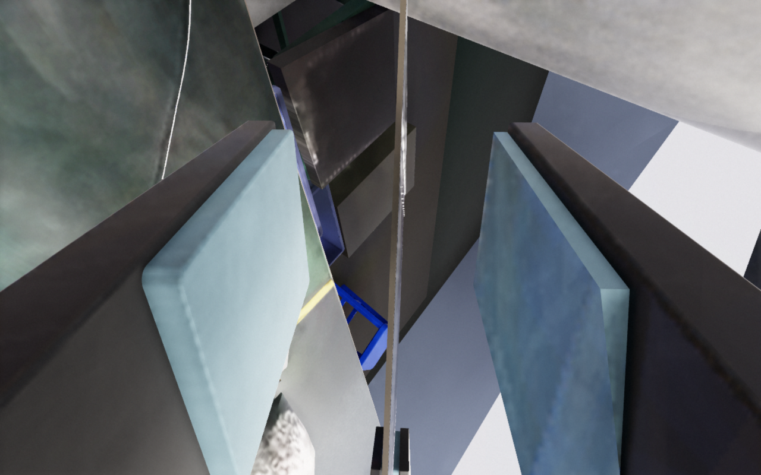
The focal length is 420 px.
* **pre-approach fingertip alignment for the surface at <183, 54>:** 11.9 centimeters left, 0.2 centimeters up
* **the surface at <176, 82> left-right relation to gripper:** Left
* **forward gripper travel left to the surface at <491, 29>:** 19.3 centimeters
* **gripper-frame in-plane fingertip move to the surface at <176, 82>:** 12.5 centimeters left, 1.3 centimeters down
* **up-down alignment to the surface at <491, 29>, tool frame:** 1.5 centimeters up
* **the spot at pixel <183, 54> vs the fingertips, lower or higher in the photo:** Higher
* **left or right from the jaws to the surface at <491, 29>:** Right
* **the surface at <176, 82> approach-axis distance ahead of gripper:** 18.6 centimeters
